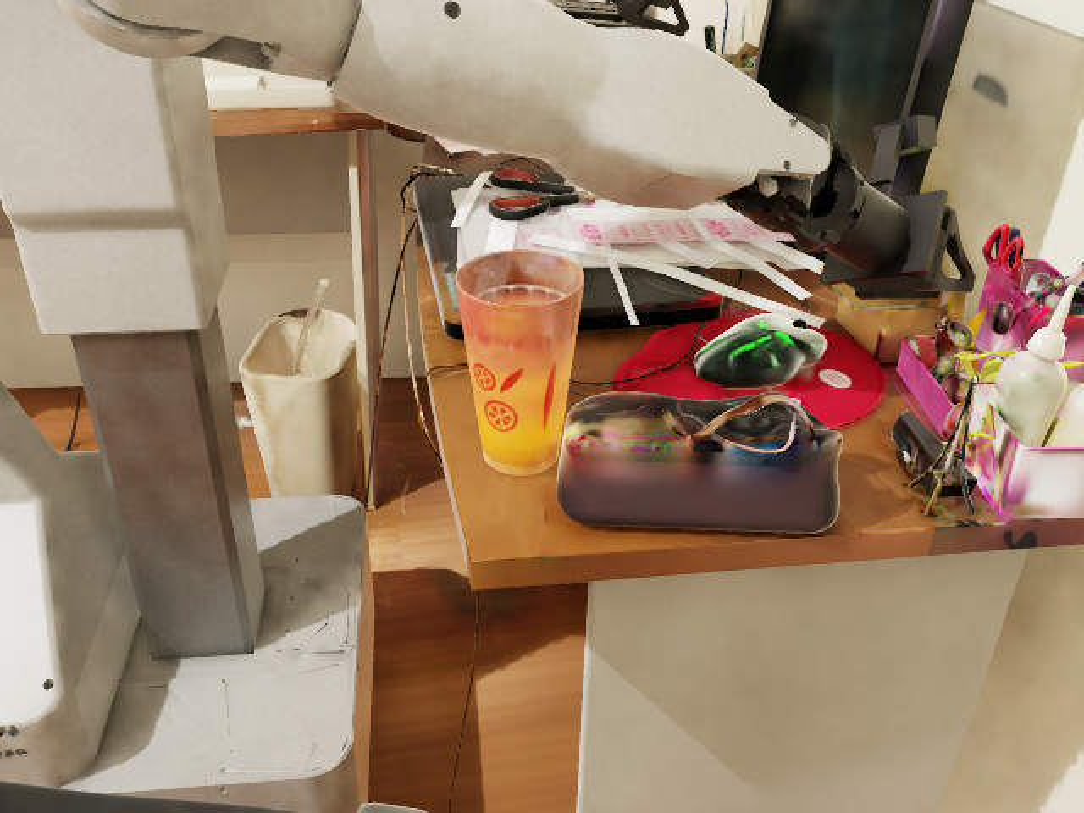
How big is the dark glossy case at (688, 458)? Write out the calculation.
True size ≈ 17.8 cm
Edges: (560, 454), (838, 464)
Size in the image = √((838 − 560)² + (464 − 454)²) = 278 px
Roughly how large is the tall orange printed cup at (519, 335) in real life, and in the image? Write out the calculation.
True size ≈ 15.9 cm
Edges: (519, 249), (519, 475)
Size in the image = 475 − 249 = 226 px
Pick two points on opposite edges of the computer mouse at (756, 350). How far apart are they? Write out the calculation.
True size ≈ 6.4 cm
Edges: (738, 322), (780, 386)
Size in the image = √((780 − 738)² + (386 − 322)²) = 77 px
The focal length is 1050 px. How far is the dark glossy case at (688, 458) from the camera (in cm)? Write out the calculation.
Depth = focal length × true size / size in the image = 1050 × 17.8 / 278 = 67.2 cm
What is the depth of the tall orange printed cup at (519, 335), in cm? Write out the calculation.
Depth = focal length × true size / size in the image = 1050 × 15.9 / 226 = 73.9 cm
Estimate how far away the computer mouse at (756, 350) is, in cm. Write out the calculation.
Depth = focal length × true size / size in the image = 1050 × 6.4 / 77 = 87.3 cm
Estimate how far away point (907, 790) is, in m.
0.926
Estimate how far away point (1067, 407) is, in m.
0.713
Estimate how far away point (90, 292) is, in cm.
97.4
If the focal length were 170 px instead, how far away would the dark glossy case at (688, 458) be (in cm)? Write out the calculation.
Depth = focal length × true size / size in the image = 170 × 17.8 / 278 = 10.9 cm
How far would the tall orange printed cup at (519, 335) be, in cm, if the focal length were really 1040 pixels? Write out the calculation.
Depth = focal length × true size / size in the image = 1040 × 15.9 / 226 = 73.2 cm
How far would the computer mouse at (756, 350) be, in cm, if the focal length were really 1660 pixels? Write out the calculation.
Depth = focal length × true size / size in the image = 1660 × 6.4 / 77 = 138.0 cm
